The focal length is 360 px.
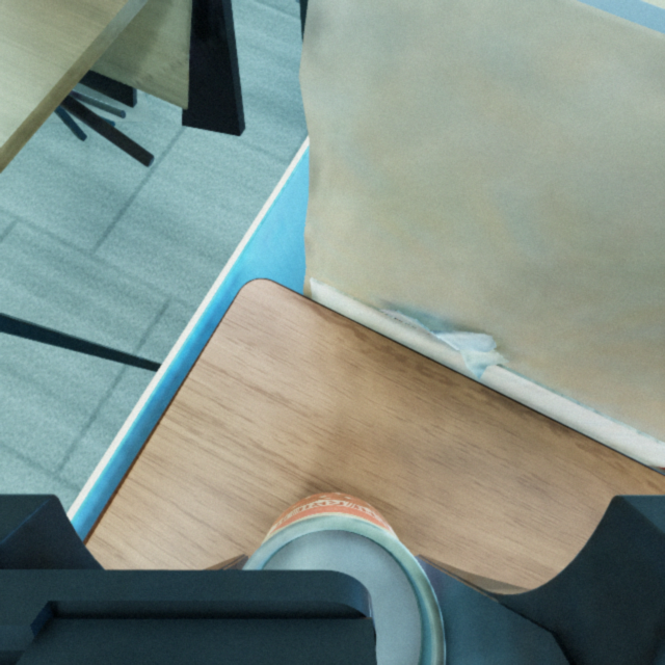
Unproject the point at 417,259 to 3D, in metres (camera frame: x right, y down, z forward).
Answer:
(0.028, -0.024, 0.119)

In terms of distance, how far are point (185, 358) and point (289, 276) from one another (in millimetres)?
146

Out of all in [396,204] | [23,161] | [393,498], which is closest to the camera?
[396,204]

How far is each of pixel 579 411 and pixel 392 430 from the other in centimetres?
9.1

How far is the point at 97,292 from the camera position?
0.941 meters

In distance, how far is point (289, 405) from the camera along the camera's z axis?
19.8 centimetres

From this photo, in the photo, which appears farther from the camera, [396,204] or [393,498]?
[393,498]

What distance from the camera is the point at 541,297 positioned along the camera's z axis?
105 mm

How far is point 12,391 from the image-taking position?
0.880 meters

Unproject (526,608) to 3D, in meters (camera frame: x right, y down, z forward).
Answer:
(0.036, 0.051, 0.066)

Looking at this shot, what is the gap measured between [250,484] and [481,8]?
0.197 meters

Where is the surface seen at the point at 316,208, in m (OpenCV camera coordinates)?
(-0.005, -0.042, 0.120)

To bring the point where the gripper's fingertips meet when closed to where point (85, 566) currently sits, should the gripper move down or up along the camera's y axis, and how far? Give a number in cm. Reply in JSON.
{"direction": "up", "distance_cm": 5.6}

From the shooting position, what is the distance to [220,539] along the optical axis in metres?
0.182

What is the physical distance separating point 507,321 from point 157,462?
183mm

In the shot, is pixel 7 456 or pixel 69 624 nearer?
pixel 69 624

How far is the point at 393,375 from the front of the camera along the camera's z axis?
0.202 meters

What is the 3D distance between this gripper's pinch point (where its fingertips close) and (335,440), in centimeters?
6.4

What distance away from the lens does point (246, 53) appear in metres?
1.129

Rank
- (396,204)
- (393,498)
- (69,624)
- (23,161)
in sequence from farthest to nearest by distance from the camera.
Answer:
(23,161), (393,498), (396,204), (69,624)

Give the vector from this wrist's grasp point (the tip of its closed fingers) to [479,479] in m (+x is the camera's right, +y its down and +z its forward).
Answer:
(0.080, -0.012, 0.052)

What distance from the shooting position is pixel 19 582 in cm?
3.3

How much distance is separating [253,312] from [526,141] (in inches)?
6.62

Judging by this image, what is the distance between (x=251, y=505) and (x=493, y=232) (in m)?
0.171

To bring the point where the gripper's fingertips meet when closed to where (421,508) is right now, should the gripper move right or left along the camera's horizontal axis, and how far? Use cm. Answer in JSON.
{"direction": "right", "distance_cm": 4.8}

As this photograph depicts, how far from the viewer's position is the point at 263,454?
192mm
